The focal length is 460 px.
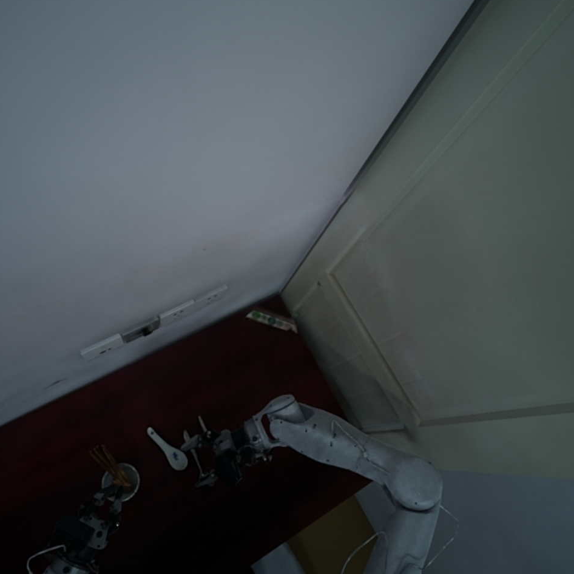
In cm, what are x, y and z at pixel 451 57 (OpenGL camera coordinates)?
(21.0, 29.3, -59.3)

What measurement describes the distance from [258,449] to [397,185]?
65.3 centimetres

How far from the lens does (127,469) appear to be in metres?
1.226

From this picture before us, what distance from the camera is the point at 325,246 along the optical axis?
111.1cm

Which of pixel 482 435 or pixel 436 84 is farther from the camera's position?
pixel 482 435

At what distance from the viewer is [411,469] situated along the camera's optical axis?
918 mm

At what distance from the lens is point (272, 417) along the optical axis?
3.446 feet

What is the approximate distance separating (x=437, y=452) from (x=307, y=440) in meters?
0.313

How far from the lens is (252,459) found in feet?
3.533

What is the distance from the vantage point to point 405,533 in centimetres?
86.3

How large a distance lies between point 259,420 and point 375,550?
351 mm

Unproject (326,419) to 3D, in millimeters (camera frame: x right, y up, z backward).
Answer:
(88, -297, -1039)

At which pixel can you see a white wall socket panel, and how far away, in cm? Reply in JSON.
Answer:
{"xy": [190, 305], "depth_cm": 105.1}

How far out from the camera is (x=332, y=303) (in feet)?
3.984

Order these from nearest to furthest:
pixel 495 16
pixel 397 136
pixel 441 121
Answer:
1. pixel 495 16
2. pixel 441 121
3. pixel 397 136

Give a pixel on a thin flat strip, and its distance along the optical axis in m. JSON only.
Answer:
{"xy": [267, 321], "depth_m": 1.440}

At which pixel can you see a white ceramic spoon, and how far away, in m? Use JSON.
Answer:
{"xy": [178, 456], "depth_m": 1.261}

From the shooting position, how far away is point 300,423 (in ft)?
3.491

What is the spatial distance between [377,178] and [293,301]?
684 mm

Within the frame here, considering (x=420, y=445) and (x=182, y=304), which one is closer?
(x=182, y=304)
